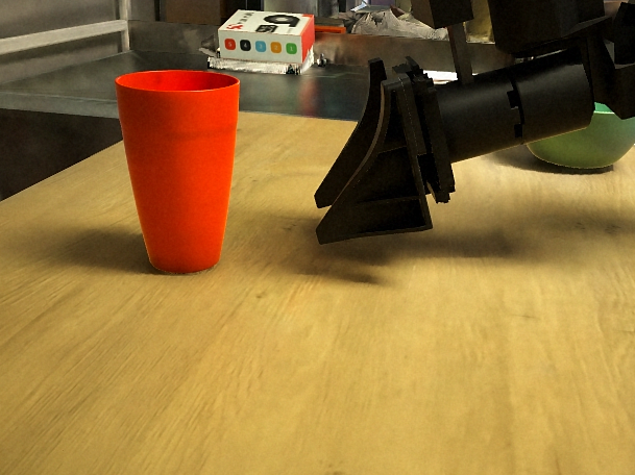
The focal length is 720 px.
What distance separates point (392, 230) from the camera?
48.2cm

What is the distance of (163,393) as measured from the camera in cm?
37.4

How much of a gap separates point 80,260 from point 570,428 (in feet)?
1.154

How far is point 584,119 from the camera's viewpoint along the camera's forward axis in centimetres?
48.8

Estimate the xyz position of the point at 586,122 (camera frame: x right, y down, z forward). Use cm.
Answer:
(18.7, -8.0, 49.1)

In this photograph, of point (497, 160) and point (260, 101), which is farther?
point (260, 101)

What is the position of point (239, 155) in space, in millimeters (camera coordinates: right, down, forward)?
(-87, -91, 798)

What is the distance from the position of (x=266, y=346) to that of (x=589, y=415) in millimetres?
181

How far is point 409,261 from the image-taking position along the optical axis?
54.0 cm

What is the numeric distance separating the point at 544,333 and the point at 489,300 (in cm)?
5.1

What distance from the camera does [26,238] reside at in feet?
1.840

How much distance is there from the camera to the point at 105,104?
1.064m

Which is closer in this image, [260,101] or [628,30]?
[628,30]

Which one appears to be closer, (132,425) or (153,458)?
(153,458)

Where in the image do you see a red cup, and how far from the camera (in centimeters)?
[172,156], 46.2 centimeters

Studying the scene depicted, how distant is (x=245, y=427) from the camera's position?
1.145 ft

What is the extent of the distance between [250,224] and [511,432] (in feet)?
1.028

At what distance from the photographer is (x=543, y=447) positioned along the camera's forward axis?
0.340 m
